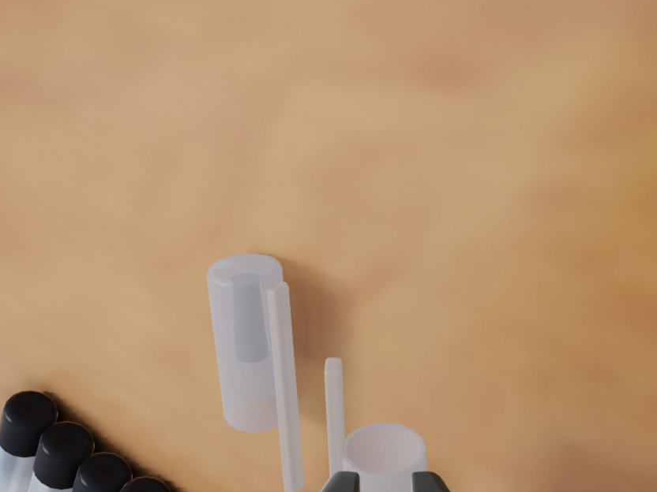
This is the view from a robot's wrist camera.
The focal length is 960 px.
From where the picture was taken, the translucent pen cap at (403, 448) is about 0.119 m away.
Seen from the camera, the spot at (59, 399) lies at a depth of 0.173 m.
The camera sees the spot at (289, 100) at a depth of 0.126 m.
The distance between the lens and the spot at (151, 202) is 0.145 m.
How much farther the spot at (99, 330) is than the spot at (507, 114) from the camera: 0.049 m.
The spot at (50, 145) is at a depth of 0.150 m.
